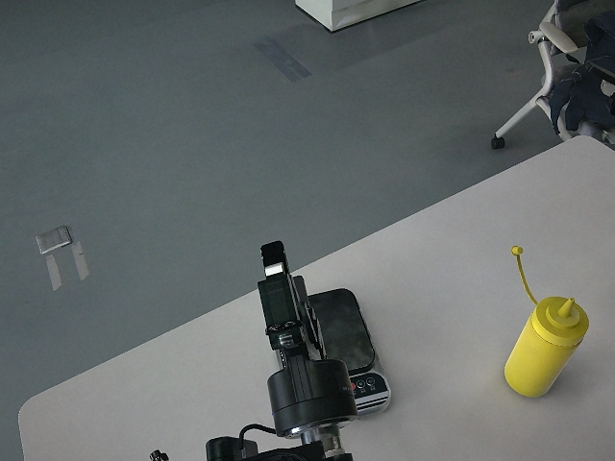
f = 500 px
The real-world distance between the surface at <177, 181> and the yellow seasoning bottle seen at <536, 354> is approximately 1.8 m.
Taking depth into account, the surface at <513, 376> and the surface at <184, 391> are 0.5 m apart.
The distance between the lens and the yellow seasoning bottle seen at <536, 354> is 0.6 m.
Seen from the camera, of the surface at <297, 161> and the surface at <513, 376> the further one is the surface at <297, 161>.
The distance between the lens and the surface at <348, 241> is 1.9 m.
